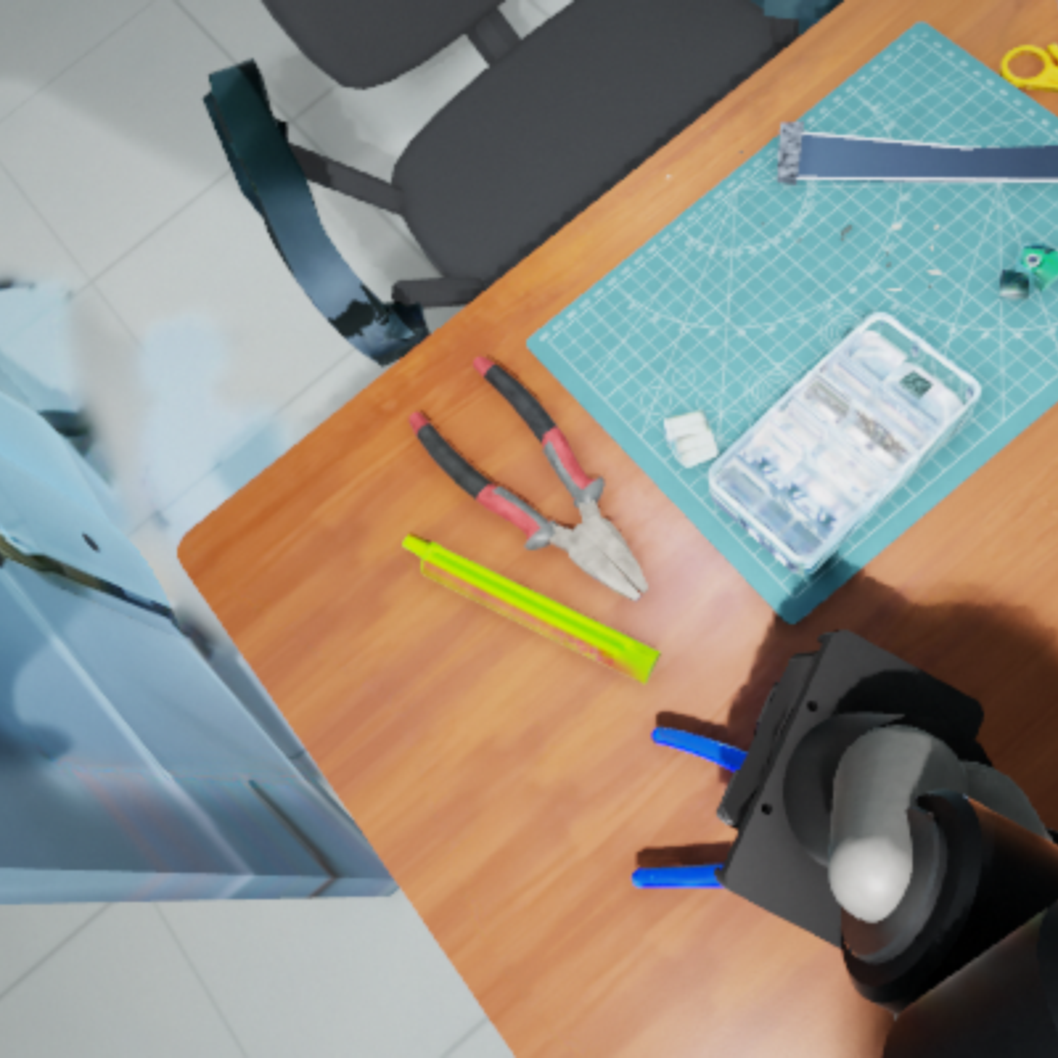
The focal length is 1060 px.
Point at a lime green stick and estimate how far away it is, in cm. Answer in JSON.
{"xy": [461, 569], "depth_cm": 56.0}
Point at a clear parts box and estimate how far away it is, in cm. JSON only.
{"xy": [847, 413], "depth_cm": 54.9}
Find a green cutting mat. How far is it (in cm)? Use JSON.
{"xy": [638, 342], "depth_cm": 59.0}
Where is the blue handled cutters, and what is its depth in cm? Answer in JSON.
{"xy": [720, 749], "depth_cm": 48.1}
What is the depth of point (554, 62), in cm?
105.3
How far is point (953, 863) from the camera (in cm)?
25.8
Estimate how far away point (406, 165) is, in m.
1.05
